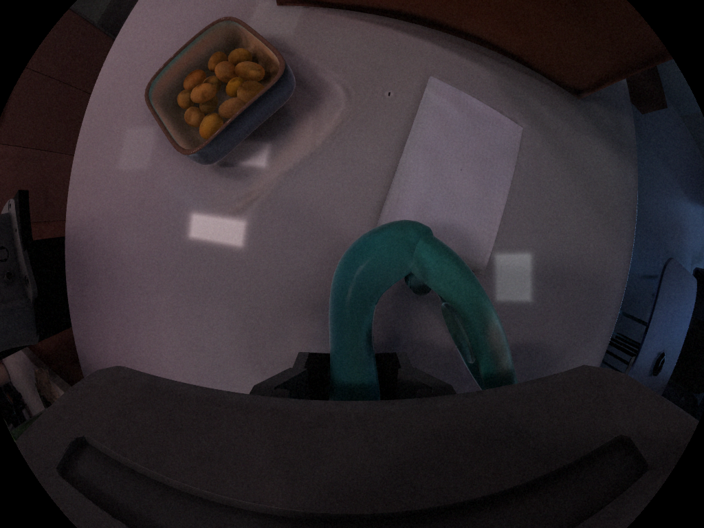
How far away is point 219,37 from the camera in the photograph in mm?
127

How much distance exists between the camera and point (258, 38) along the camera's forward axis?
0.115m

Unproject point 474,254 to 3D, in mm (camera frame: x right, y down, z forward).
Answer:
(88, -7, 176)

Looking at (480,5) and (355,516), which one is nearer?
(355,516)

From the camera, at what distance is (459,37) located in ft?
0.491

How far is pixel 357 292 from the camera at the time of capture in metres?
0.091

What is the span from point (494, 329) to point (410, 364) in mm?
38

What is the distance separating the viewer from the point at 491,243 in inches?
6.90

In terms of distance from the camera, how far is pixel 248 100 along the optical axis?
0.467ft

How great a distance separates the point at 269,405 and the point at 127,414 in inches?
1.72

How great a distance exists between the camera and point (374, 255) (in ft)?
0.296

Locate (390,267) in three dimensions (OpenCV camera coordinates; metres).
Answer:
(0.013, 0.001, 0.090)

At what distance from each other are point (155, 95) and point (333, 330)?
0.206 meters

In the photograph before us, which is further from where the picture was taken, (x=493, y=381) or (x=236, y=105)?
(x=236, y=105)

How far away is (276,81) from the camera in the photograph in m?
0.121

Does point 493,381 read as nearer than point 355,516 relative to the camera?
No

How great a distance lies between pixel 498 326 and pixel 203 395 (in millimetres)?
108
